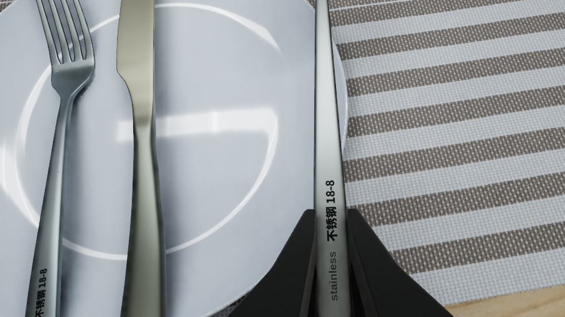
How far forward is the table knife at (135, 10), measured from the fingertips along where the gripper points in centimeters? Approx. 11.4 centimetres.
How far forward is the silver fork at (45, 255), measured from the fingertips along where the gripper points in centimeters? Approx. 2.3 centimetres.
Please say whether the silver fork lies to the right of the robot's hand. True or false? false
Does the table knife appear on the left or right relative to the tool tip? Left, no doubt.
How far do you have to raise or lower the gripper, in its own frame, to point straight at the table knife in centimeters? Just 4.1 centimetres up.
